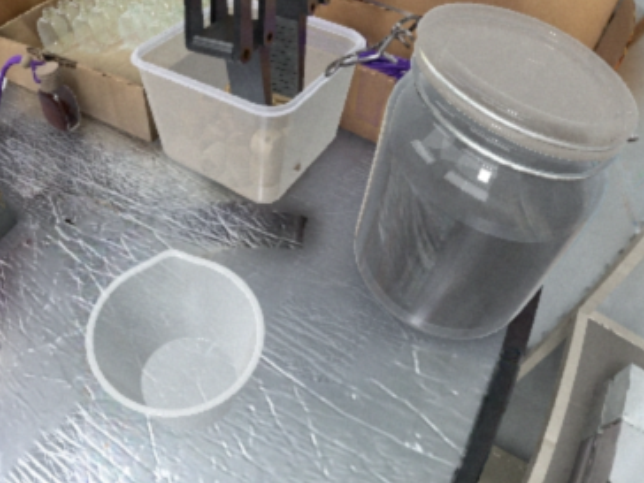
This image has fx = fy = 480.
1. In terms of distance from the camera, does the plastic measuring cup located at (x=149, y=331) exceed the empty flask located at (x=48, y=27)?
No
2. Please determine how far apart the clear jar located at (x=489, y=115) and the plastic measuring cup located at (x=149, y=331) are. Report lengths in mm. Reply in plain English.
Approximately 180 mm.
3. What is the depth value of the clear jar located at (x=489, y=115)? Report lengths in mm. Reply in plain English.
I'd estimate 161 mm.
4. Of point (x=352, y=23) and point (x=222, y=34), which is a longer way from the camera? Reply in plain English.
Point (x=352, y=23) is further.
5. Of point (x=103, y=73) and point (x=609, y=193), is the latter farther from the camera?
Yes
